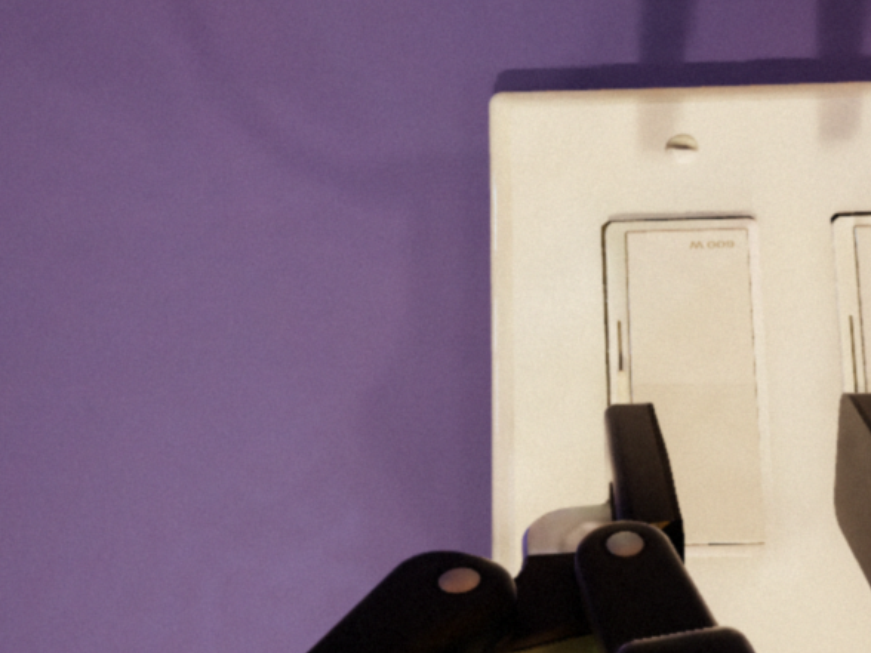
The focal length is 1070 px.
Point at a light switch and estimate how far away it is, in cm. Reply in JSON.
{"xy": [701, 403], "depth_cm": 20.8}
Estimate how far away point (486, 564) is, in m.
0.116
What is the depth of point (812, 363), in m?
0.211
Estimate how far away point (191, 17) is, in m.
0.234
